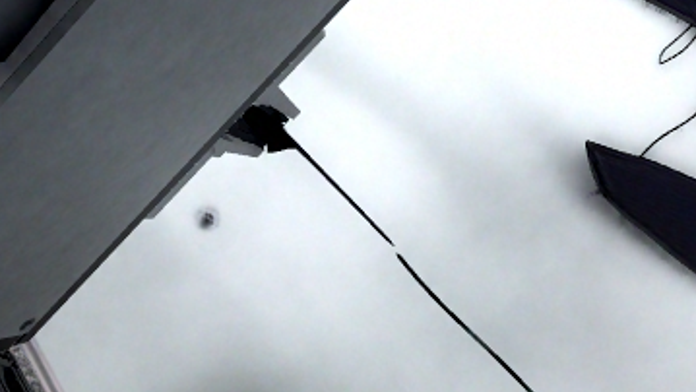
The vector from the black pointed strap seen at (658, 198) to the surface at (68, 43) has a length of 325 millimeters.
The camera is separated from the surface at (167, 299) by 351 millimeters.
Of the surface at (185, 20) and the black pointed strap seen at (658, 198), the one nearer the lens is the surface at (185, 20).
The vector from the surface at (462, 311) to the surface at (439, 24) has a length of 148 millimeters.
In camera coordinates, the surface at (68, 43) has a depth of 111 millimeters.
Along the camera's viewing axis, the surface at (74, 231) is 165 millimeters out.
